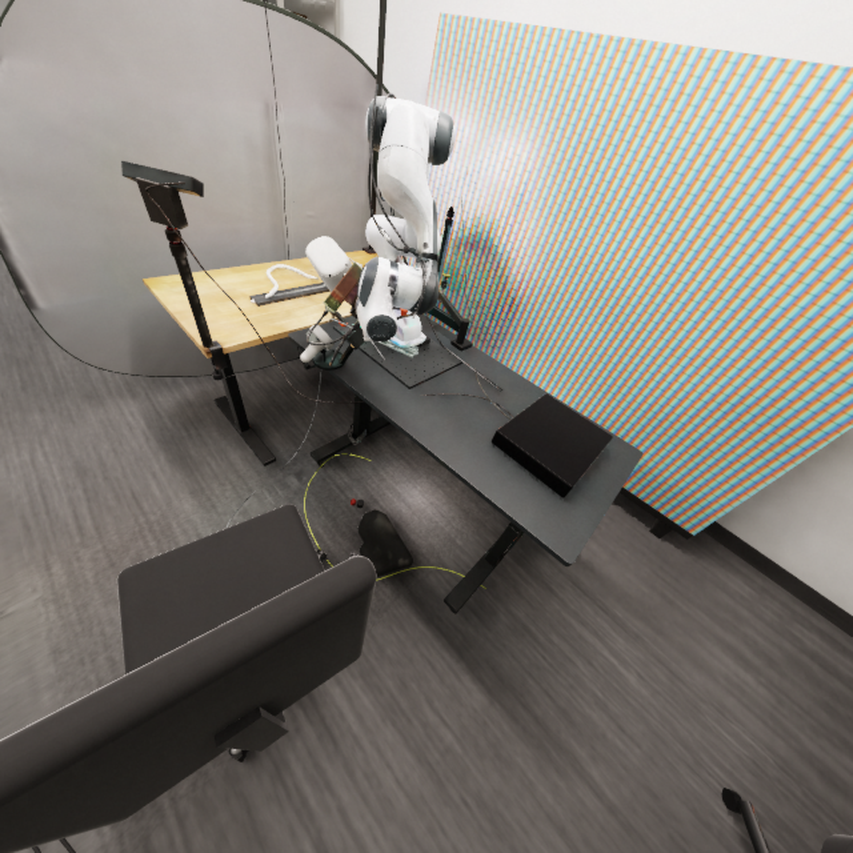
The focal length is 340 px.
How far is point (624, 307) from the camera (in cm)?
151.9
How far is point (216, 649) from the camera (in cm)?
34.8
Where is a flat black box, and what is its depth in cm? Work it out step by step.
Position in the image: (547, 453)
Opposite edges: (518, 413), (588, 468)
Size in pixels = sqrt((588 - 518)^2 + (468 - 413)^2) = 89 px
Physical size: about 26.8 cm
Depth = focal length * physical size / size in pixels = 340 * 26.8 / 89 = 102.4 cm
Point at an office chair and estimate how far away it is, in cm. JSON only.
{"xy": [125, 745], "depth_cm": 32.7}
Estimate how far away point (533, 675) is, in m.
1.292
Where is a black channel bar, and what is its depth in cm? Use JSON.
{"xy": [293, 293], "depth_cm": 149.2}
